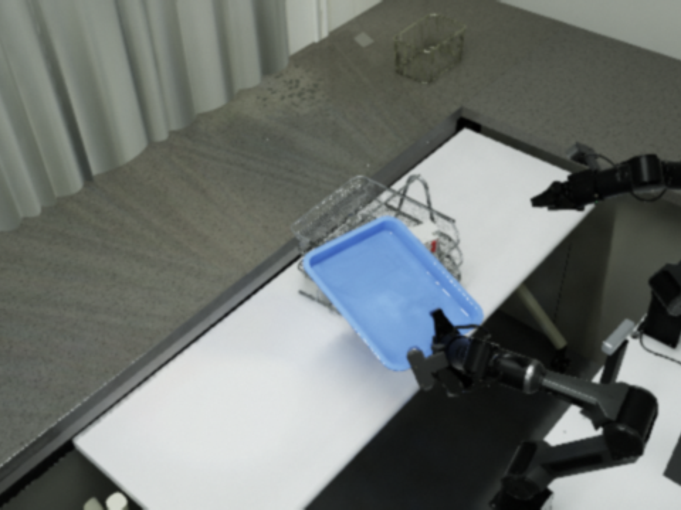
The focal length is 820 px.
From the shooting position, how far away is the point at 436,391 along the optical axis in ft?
9.083

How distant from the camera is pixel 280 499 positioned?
1.621 meters

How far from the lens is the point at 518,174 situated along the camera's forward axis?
7.718 feet

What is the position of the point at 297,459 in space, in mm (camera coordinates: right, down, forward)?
(-89, 423, 1686)

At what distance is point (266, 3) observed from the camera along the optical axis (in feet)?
8.036

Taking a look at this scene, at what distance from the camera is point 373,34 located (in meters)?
2.782

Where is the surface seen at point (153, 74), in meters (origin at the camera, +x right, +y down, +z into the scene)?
(-0.508, -0.492, 2.226)

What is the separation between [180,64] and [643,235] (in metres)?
1.424

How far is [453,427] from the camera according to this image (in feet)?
8.737

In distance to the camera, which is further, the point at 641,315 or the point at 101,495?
the point at 641,315

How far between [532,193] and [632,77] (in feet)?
1.925

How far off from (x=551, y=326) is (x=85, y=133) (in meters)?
1.622

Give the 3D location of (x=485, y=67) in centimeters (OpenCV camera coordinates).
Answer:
(46.4, -60.0, 260.8)

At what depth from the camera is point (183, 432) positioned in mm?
1743

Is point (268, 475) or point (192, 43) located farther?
point (192, 43)

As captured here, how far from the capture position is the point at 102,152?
7.280ft

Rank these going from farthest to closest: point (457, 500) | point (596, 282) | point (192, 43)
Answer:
point (596, 282) → point (457, 500) → point (192, 43)

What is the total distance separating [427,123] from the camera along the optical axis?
7.829 ft

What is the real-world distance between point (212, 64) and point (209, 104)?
128 millimetres

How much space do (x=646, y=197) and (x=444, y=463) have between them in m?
1.013

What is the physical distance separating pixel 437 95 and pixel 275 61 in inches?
20.71

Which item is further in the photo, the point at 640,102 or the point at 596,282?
the point at 596,282

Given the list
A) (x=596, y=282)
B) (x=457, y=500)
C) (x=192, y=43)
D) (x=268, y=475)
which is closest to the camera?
(x=268, y=475)
